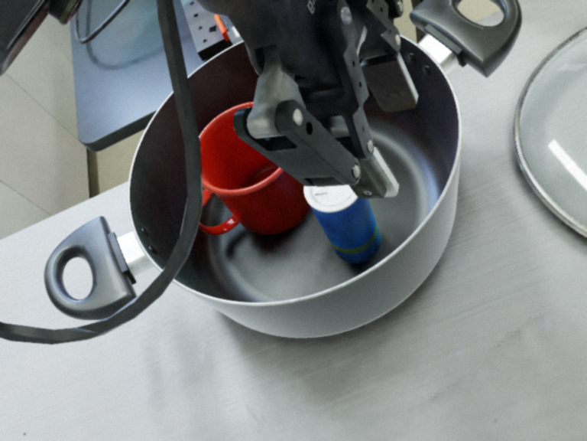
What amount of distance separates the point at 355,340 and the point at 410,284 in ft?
0.222

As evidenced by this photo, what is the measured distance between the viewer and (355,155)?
0.709 feet

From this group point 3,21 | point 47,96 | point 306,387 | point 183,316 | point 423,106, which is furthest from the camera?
point 47,96

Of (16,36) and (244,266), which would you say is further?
(244,266)

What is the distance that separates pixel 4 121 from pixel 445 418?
5.034 feet

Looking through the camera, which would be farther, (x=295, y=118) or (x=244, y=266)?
(x=244, y=266)

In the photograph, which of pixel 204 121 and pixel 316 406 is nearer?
pixel 316 406

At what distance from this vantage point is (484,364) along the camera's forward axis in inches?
12.81

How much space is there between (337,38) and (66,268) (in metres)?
0.405

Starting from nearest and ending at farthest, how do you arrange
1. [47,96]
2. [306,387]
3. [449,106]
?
[449,106] < [306,387] < [47,96]

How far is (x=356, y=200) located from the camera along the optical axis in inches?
12.29

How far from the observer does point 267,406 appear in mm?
355

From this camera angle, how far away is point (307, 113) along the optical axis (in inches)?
6.82

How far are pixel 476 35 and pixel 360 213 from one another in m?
0.147

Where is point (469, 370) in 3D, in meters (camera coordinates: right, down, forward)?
(0.121, 0.103, 0.326)

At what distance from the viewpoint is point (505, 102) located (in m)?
0.422

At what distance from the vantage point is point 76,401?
40.5 cm

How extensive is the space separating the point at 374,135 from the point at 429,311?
17.4cm

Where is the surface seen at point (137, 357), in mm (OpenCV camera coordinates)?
(-135, 117, 408)

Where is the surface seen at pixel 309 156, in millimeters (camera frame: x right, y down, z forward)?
(6, -25, 183)

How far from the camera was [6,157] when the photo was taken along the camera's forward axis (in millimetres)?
1364

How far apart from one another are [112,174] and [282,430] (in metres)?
1.740

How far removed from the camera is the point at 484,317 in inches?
13.40
